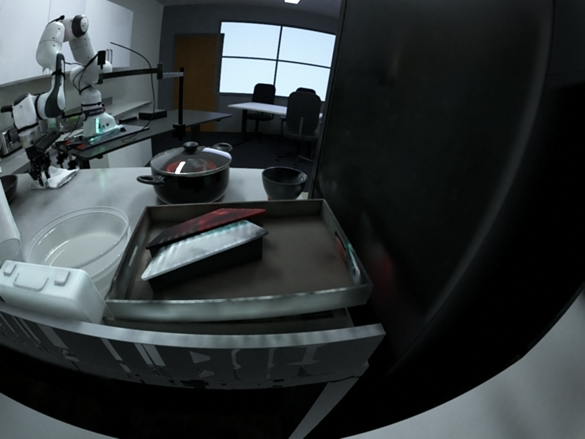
How do the surface at (x=434, y=275) and the glass pot lid located at (x=209, y=159) compare, which is closer to the camera?
Answer: surface at (x=434, y=275)
Straight-line distance, the black rectangular box located at (x=234, y=253) to the black pot located at (x=216, y=184)? Report lengths in meters. Number only.
Answer: 0.326
From the camera's point of view, which is nearer: the black pot located at (x=216, y=184) or the black rectangular box located at (x=234, y=253)?
Answer: black rectangular box
